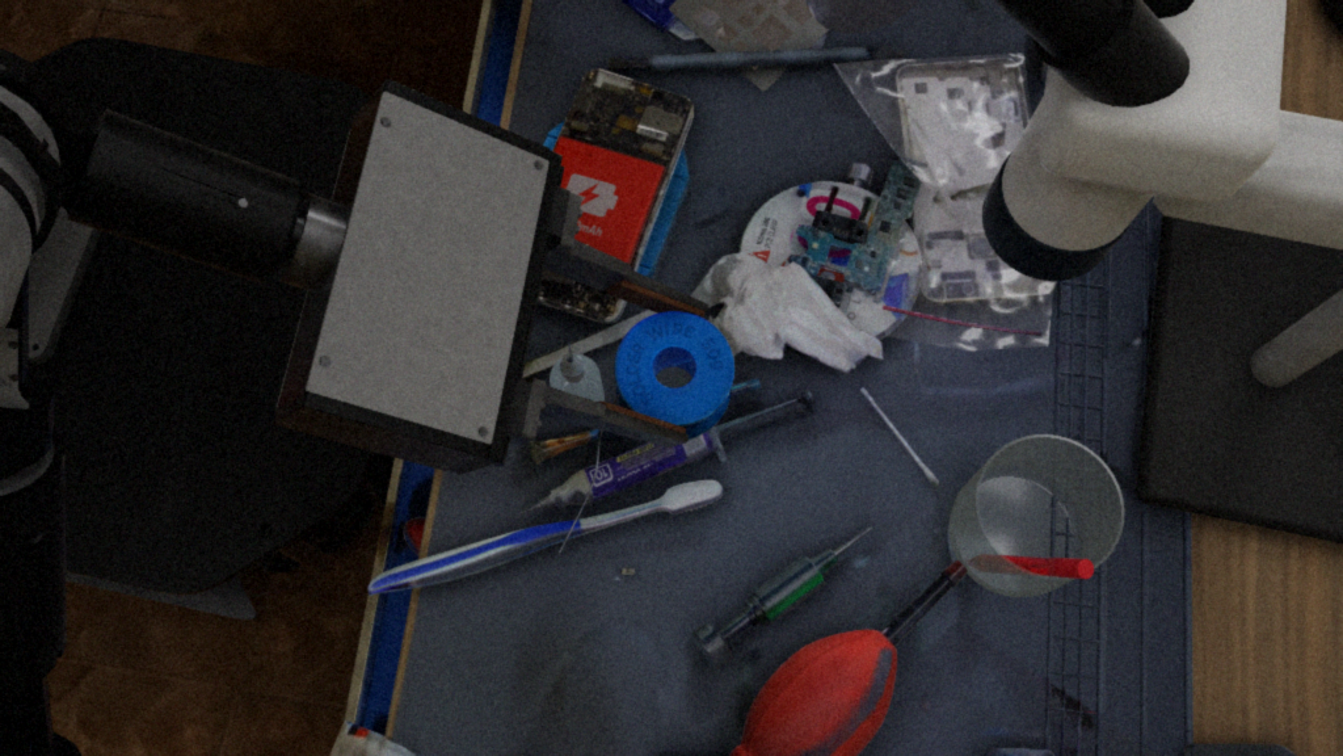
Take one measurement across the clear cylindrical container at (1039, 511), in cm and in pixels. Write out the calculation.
Physical span ≈ 9.1 cm
Edges: (955, 556), (1112, 473)
Apparent span = √((1112 − 955)² + (556 − 473)²) = 178 px
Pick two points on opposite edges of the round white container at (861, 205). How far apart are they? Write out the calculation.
Physical span ≈ 8.4 cm
Edges: (742, 236), (879, 197)
Apparent span = √((879 − 742)² + (236 − 197)²) = 142 px
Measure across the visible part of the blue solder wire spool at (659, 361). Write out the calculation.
Physical span ≈ 5.7 cm
Edges: (620, 343), (730, 394)
Apparent span = √((730 − 620)² + (394 − 343)²) = 121 px
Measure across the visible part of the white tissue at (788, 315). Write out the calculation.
Physical span ≈ 5.5 cm
Edges: (782, 359), (796, 262)
Apparent span = √((796 − 782)² + (359 − 262)²) = 98 px
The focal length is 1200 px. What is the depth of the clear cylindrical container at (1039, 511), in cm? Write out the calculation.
Distance = focal length × physical span / apparent span = 1200 × 9.1 / 178 = 61.3 cm
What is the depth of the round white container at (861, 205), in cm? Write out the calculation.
Distance = focal length × physical span / apparent span = 1200 × 8.4 / 142 = 71.0 cm
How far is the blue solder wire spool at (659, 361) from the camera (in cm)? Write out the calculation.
Distance = focal length × physical span / apparent span = 1200 × 5.7 / 121 = 56.5 cm
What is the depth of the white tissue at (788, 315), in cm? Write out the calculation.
Distance = focal length × physical span / apparent span = 1200 × 5.5 / 98 = 67.3 cm
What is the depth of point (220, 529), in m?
1.07
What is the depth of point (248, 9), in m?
1.62
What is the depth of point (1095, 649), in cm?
63.6
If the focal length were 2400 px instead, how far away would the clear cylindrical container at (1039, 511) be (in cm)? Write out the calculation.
Distance = focal length × physical span / apparent span = 2400 × 9.1 / 178 = 122.7 cm
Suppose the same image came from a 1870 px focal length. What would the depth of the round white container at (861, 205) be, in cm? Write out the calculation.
Distance = focal length × physical span / apparent span = 1870 × 8.4 / 142 = 110.6 cm
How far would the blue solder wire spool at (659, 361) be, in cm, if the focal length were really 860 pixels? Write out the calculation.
Distance = focal length × physical span / apparent span = 860 × 5.7 / 121 = 40.5 cm
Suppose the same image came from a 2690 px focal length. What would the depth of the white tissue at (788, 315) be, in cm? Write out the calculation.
Distance = focal length × physical span / apparent span = 2690 × 5.5 / 98 = 151.0 cm
